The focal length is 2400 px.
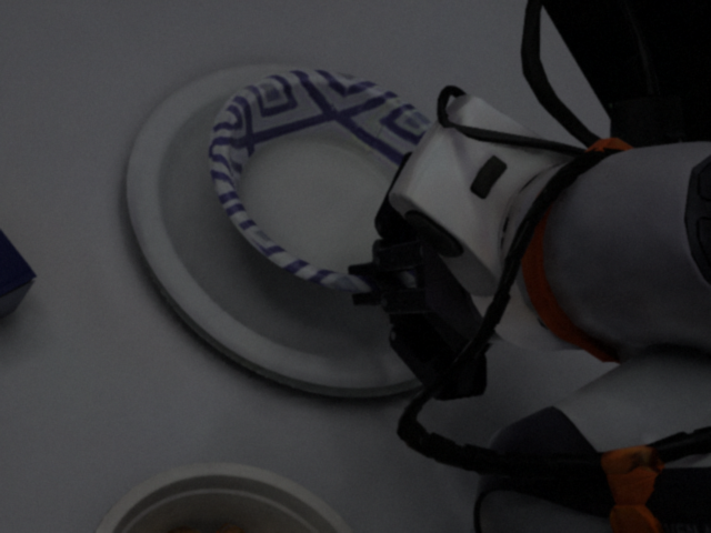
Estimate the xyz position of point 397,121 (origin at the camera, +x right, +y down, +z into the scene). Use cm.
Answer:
(2.4, -8.3, 136.9)

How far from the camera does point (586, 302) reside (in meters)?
1.048

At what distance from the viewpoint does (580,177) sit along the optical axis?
1.072m

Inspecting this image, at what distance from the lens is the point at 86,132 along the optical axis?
1369 millimetres

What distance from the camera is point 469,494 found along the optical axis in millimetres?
1318

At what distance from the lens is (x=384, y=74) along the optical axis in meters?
1.470

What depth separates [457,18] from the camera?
151.7cm

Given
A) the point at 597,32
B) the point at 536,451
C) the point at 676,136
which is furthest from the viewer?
the point at 597,32

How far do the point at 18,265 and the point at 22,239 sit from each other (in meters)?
0.066

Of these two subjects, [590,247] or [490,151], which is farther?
[490,151]

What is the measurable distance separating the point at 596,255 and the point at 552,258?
4.1 centimetres

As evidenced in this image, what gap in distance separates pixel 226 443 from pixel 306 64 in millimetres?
278

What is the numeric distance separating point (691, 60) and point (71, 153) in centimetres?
140.5

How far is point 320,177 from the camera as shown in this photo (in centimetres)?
136.6

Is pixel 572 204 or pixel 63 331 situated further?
pixel 63 331

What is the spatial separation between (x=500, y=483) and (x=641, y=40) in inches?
11.33

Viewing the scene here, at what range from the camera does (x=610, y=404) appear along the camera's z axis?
40.14 inches

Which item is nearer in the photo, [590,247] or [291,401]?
[590,247]

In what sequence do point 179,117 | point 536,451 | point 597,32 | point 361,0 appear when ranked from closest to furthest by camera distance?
point 536,451 → point 179,117 → point 361,0 → point 597,32

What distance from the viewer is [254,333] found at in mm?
1307

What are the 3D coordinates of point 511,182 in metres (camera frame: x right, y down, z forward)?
(0.072, -0.039, 1.106)

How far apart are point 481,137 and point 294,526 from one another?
9.31 inches

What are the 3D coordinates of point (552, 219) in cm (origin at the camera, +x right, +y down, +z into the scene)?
(8.8, -2.1, 106.8)
